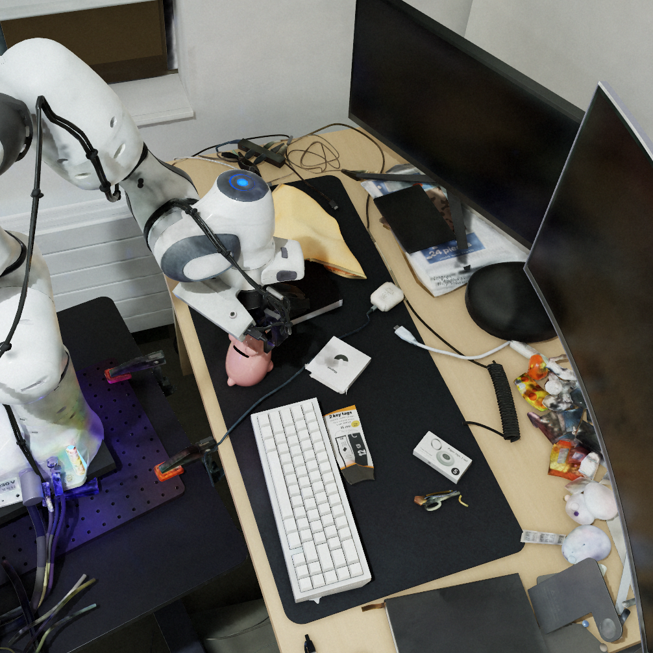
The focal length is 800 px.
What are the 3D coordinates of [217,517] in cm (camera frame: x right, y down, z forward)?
(-17.7, 30.9, 129.6)

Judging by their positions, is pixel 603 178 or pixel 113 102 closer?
pixel 113 102

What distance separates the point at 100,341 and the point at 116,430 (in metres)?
0.204

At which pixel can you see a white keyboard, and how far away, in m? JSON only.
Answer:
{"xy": [291, 435], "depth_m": 1.327}

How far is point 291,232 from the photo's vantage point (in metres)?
1.604

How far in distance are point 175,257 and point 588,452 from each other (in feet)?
2.555

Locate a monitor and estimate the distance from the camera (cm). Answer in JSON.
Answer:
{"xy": [646, 324], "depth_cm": 113.5}

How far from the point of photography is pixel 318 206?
5.416 ft

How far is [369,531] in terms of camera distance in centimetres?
126.4

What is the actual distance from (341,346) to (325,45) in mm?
787

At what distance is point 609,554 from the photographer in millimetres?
1275

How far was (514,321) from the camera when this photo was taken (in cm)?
148.0

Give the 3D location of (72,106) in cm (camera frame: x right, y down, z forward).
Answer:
(-26.1, -22.5, 81.4)

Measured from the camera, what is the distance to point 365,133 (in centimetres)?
186.1

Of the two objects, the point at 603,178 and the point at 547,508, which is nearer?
the point at 603,178

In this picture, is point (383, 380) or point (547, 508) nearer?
point (547, 508)

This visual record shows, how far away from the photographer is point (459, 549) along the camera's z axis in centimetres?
125.7

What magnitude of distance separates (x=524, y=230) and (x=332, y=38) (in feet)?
2.270

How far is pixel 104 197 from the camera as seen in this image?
6.458ft
